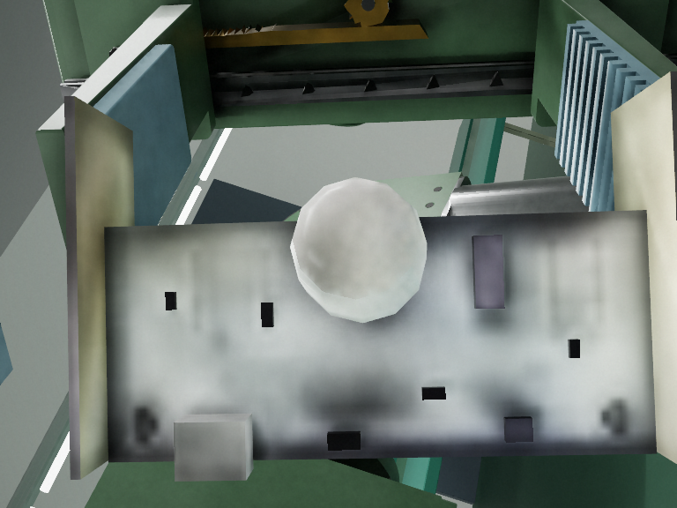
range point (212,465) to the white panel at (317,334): 2.0 cm
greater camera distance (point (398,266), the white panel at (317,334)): the white panel at (317,334)
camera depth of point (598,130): 11.2 cm
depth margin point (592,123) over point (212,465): 2.8 cm
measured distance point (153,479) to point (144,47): 33.1 cm
